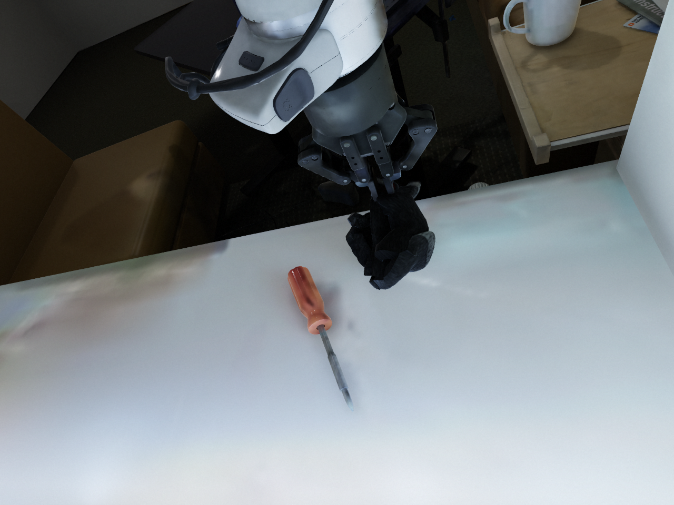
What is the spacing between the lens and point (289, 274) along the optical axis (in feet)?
1.578

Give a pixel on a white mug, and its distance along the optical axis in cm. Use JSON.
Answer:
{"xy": [555, 22], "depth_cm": 64.7}

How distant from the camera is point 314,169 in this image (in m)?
0.370

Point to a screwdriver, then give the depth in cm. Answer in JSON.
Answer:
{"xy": [313, 309], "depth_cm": 44.4}

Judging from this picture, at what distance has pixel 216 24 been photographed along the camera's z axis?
1214 millimetres

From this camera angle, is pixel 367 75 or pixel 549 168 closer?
pixel 367 75

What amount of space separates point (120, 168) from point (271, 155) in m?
0.715

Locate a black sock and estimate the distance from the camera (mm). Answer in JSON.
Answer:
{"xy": [389, 243], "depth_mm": 387}

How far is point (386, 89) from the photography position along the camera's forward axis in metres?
0.287

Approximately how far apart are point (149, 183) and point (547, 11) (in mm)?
1353

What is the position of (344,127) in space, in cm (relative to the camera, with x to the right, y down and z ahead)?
(0.5, -9.6, 29.4)

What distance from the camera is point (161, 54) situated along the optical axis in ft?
4.059

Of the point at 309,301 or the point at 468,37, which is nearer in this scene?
the point at 309,301

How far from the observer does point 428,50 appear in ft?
6.749

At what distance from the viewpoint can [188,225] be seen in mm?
1545

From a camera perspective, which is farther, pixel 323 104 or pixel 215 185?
pixel 215 185

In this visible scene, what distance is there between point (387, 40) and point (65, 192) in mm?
1550

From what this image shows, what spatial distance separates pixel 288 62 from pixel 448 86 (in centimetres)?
187.1

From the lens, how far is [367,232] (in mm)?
442

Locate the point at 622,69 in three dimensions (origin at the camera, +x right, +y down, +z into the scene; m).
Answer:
(0.448, -0.287, 0.602)
